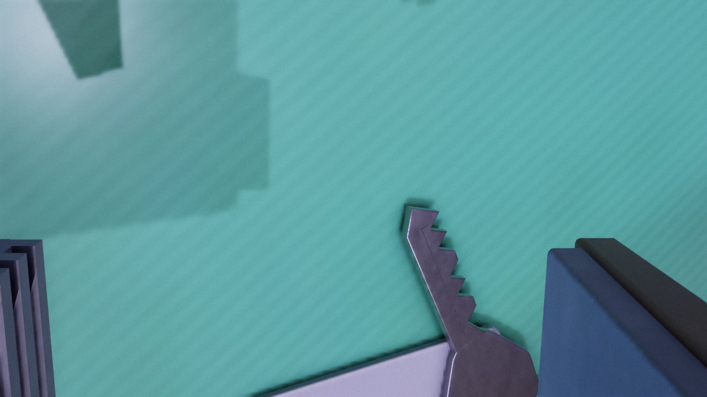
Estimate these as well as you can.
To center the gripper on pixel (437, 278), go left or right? right
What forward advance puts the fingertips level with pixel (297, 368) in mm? 75 millimetres
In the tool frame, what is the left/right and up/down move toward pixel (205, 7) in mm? left by 17 millimetres, up by 30 millimetres
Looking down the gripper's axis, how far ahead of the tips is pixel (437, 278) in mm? 82 millimetres
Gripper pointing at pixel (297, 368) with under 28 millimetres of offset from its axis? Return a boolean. false
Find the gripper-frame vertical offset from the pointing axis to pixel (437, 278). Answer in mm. down by 24 millimetres
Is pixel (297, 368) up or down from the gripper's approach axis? down
